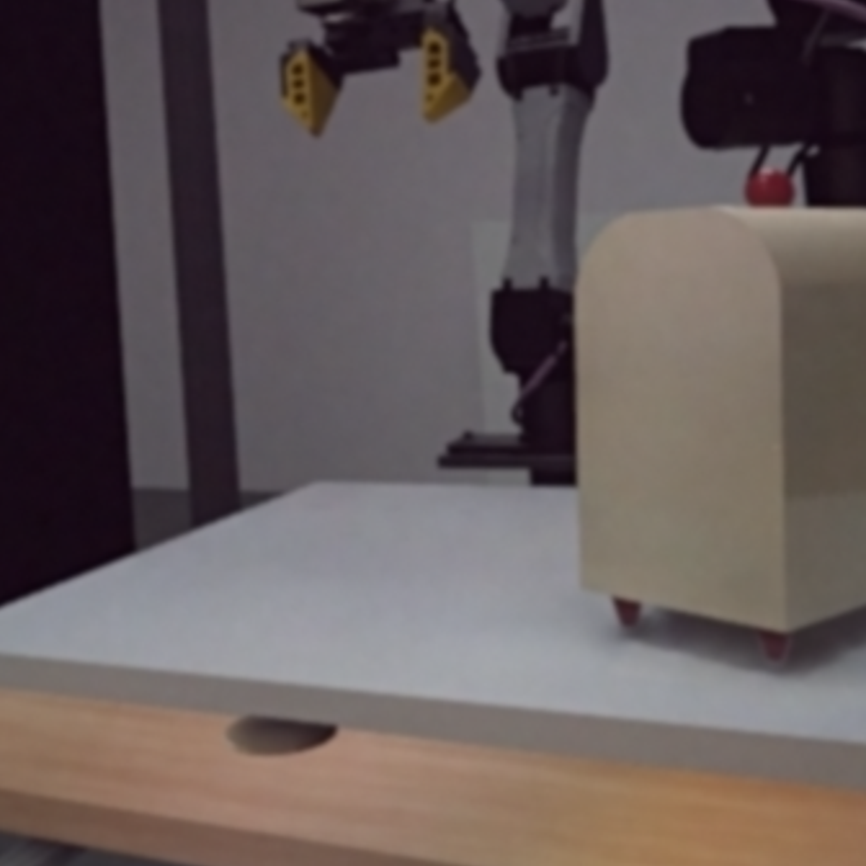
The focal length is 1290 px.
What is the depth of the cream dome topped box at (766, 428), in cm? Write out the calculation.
Real span ~ 22.1 cm
Opposite edges: (696, 613), (850, 209)
Span in the image = sqrt((850 - 696)**2 + (613 - 209)**2) = 432 px
Depth = focal length * real span / span in the image = 1290 * 22.1 / 432 = 66.0 cm
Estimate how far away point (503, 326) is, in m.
1.186
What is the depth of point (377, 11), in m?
0.994
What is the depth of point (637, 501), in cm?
65.3
